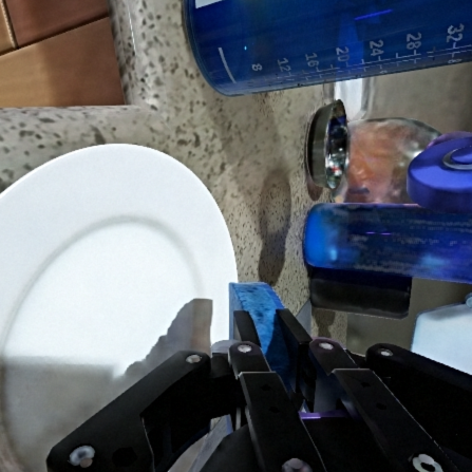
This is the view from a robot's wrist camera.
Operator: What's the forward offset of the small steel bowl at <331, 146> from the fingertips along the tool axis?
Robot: around 38.3 centimeters
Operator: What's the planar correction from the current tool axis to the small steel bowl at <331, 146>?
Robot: right by 17.2 centimeters, up by 11.2 centimeters
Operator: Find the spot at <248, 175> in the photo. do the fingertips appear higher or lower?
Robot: lower
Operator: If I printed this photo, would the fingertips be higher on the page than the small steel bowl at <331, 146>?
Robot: no
